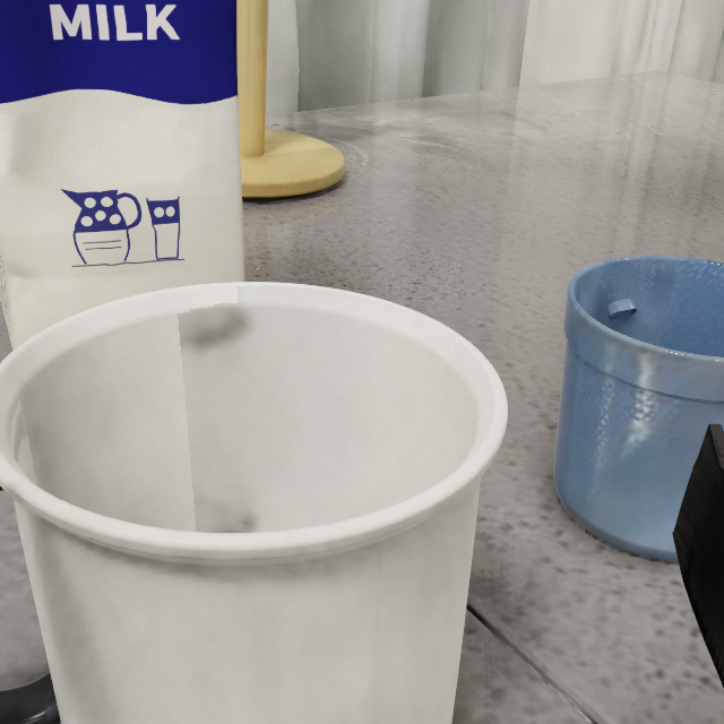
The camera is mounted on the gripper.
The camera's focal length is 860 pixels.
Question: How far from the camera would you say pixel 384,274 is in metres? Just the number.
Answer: 0.435

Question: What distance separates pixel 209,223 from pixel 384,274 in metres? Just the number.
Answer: 0.174

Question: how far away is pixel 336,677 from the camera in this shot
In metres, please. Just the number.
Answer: 0.140

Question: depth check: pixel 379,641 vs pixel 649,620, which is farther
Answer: pixel 649,620

